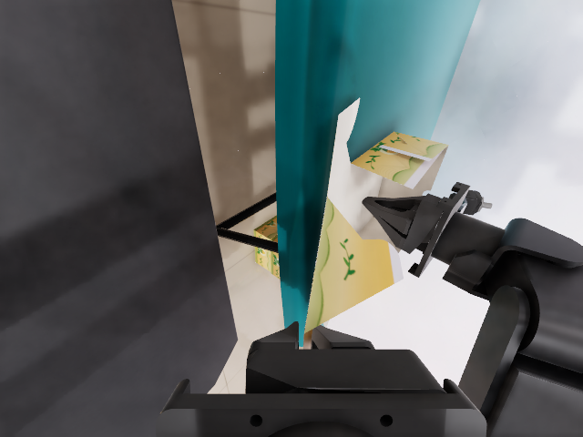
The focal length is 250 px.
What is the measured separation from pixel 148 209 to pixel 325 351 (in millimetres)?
191

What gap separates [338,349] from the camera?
10.3cm

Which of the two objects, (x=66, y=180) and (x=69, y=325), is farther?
(x=69, y=325)

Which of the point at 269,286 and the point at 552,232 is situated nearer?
the point at 552,232

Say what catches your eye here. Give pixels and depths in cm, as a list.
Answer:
- partly folded box (359, 238): 18.0 cm

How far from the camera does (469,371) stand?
0.23 m

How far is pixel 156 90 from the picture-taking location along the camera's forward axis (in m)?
0.19

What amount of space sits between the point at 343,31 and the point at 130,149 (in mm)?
173

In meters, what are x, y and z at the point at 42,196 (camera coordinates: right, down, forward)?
(-0.159, -0.014, 0.159)

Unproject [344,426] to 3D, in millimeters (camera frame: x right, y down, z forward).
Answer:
(16, 63, 76)

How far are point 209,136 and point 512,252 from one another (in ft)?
1.67

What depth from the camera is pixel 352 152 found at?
25.1 centimetres

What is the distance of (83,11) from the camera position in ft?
0.47

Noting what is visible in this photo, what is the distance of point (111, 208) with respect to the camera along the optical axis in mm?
194

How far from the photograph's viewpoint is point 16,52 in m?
0.13

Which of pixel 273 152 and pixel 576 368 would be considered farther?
pixel 273 152

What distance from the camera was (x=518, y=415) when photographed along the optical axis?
188 mm

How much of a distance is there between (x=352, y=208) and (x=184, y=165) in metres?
0.20
